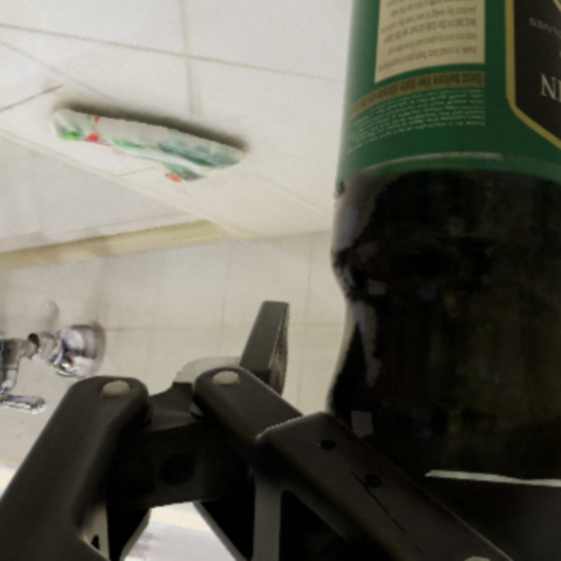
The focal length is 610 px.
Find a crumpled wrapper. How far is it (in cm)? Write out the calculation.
Location: (196, 164)
Endpoints: (50, 117), (228, 169)
Size in the image = sqrt((228 - 50)^2 + (169 - 117)^2) = 185 px
Physical size: about 11.0 cm
Distance = focal length * physical size / size in the image = 610 * 11.0 / 185 = 36.3 cm
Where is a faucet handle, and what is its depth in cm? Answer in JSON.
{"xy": [35, 401], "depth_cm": 63.3}
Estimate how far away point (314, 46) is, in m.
0.29
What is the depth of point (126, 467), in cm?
10.2
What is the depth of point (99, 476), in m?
0.08
